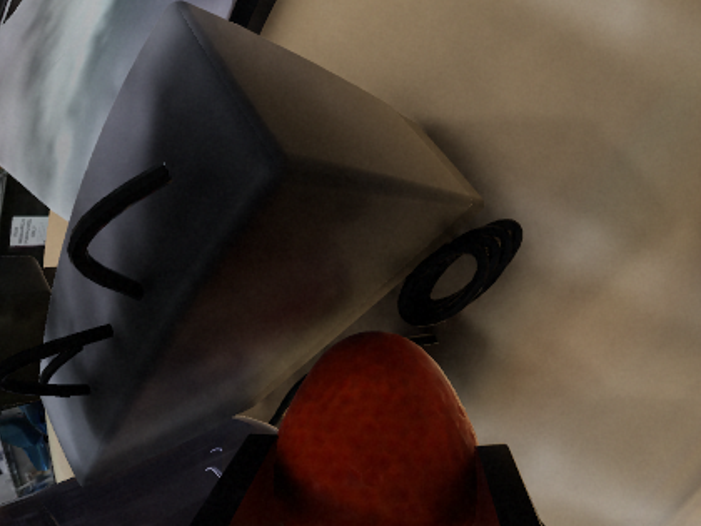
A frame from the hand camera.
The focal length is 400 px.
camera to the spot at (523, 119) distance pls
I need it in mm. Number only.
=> 86
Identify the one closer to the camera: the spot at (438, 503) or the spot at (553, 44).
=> spot at (438, 503)
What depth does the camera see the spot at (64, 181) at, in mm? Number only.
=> 117
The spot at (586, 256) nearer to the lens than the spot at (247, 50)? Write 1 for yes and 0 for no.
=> 0
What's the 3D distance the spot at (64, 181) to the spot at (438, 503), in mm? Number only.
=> 149
